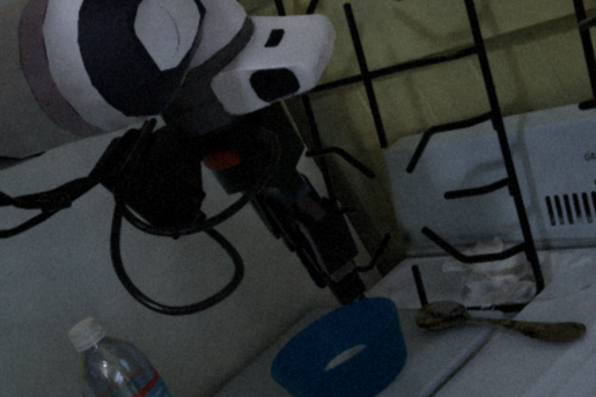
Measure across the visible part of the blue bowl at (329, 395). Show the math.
Actual size ≈ 10.6 cm
Edge pixels: (288, 392), (400, 325)
Size in pixels = √((400 − 288)² + (392 − 325)²) = 131 px
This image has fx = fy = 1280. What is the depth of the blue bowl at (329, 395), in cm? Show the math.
Distance from the camera = focal length × actual size ÷ size in pixels = 1280 × 10.6 ÷ 131 = 103.6 cm
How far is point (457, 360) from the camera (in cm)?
102.6
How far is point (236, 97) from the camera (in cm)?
83.5
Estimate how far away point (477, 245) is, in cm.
117.0
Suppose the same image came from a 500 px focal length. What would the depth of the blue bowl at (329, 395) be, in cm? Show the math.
Distance from the camera = focal length × actual size ÷ size in pixels = 500 × 10.6 ÷ 131 = 40.5 cm
